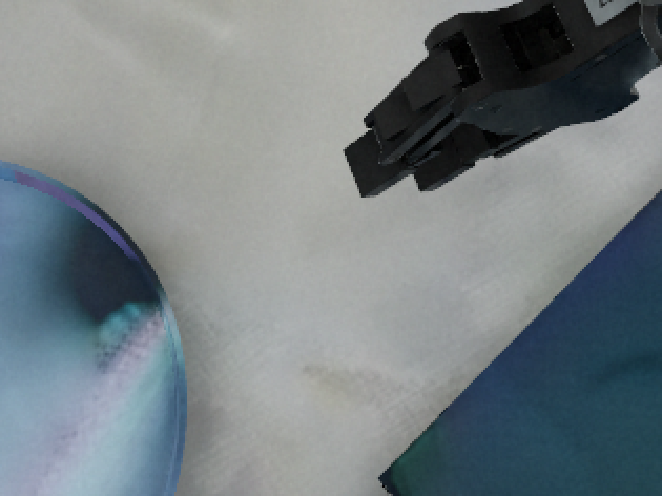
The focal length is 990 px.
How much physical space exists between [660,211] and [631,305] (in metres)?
0.04

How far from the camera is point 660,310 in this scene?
0.42 m

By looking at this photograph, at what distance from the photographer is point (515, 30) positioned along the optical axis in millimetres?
268

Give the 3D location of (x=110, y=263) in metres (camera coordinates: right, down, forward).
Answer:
(-0.102, 0.007, 0.482)

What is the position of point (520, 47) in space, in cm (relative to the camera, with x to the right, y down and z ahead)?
(5.3, -5.6, 26.8)

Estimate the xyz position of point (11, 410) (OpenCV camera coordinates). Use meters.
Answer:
(-0.145, 0.074, 0.479)

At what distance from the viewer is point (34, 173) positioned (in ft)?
1.57

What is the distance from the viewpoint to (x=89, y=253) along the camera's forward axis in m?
0.49

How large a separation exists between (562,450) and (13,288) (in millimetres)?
268

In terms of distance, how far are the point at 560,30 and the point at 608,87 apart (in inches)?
1.03

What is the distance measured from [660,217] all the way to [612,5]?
0.20 m

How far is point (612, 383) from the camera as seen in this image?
41.0 cm

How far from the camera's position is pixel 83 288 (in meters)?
0.49

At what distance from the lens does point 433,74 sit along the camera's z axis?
0.27 metres

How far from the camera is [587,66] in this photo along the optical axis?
0.852 ft

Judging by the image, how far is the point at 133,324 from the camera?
47.8cm
